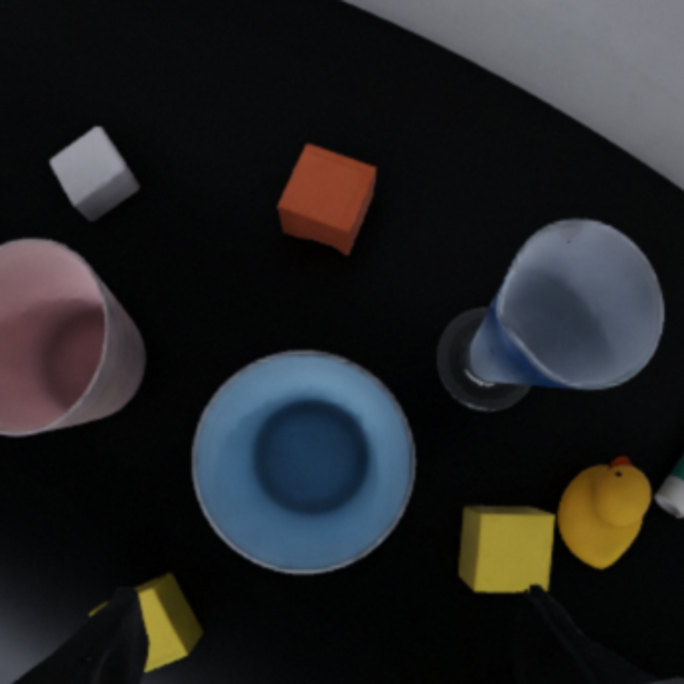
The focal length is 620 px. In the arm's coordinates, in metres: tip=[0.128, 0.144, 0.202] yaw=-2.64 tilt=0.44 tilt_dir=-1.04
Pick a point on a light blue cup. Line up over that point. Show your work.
Light blue cup: pixel (299, 485)
Where the gripper would land: (332, 540)
Offset right in the image ≈ -0.015 m
Offset up in the image ≈ 0.027 m
Image right, in the arm's axes = (cos(yaw), sin(yaw)) = (cos(-2.64), sin(-2.64)) = (-0.877, -0.481)
Image up, in the arm's axes = (-sin(yaw), cos(yaw)) = (0.481, -0.877)
Move = offset right · image right + offset up · image up = -0.015 · (-0.877, -0.481) + 0.027 · (0.481, -0.877) = (0.026, -0.016) m
Goal = tip + move = (0.128, 0.144) + (0.026, -0.016) = (0.154, 0.128) m
Length of the move = √(0.026² + (-0.016)²) = 0.031 m
Lined up before the move (within 0.02 m)? 0.031 ≥ 0.02, so no
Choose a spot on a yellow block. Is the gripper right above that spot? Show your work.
Yellow block: pixel (518, 550)
Where the gripper would land: (332, 540)
Offset right in the image ≈ 0.080 m
Offset up in the image ≈ -0.002 m
Image right, in the arm's axes = (cos(yaw), sin(yaw)) = (cos(-2.64), sin(-2.64)) = (-0.877, -0.481)
Image up, in the arm's axes = (-sin(yaw), cos(yaw)) = (0.481, -0.877)
Move = offset right · image right + offset up · image up = 0.080 · (-0.877, -0.481) + (-0.002) · (0.481, -0.877) = (-0.071, -0.037) m
Goal = tip + move = (0.128, 0.144) + (-0.071, -0.037) = (0.057, 0.107) m
Length of the move = √((-0.071)² + (-0.037)²) = 0.080 m
Lined up (within 0.02 m)? 0.080 ≥ 0.02, so no
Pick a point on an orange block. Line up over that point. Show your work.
Orange block: pixel (331, 186)
Where the gripper would land: (332, 540)
Offset right in the image ≈ 0.001 m
Offset up in the image ≈ 0.159 m
Image right, in the arm's axes = (cos(yaw), sin(yaw)) = (cos(-2.64), sin(-2.64)) = (-0.877, -0.481)
Image up, in the arm's axes = (-sin(yaw), cos(yaw)) = (0.481, -0.877)
Move = offset right · image right + offset up · image up = 0.001 · (-0.877, -0.481) + 0.159 · (0.481, -0.877) = (0.076, -0.140) m
Goal = tip + move = (0.128, 0.144) + (0.076, -0.140) = (0.204, 0.004) m
Length of the move = √(0.076² + (-0.140)²) = 0.159 m
Lined up before the move (within 0.02 m)? 0.159 ≥ 0.02, so no
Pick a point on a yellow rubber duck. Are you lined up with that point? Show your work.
Yellow rubber duck: pixel (596, 505)
Where the gripper would land: (332, 540)
Offset right in the image ≈ 0.119 m
Offset up in the image ≈ 0.016 m
Image right, in the arm's axes = (cos(yaw), sin(yaw)) = (cos(-2.64), sin(-2.64)) = (-0.877, -0.481)
Image up, in the arm's axes = (-sin(yaw), cos(yaw)) = (0.481, -0.877)
Move = offset right · image right + offset up · image up = 0.119 · (-0.877, -0.481) + 0.016 · (0.481, -0.877) = (-0.097, -0.071) m
Goal = tip + move = (0.128, 0.144) + (-0.097, -0.071) = (0.031, 0.073) m
Length of the move = √((-0.097)² + (-0.071)²) = 0.120 m
Lined up (within 0.02 m)? 0.120 ≥ 0.02, so no
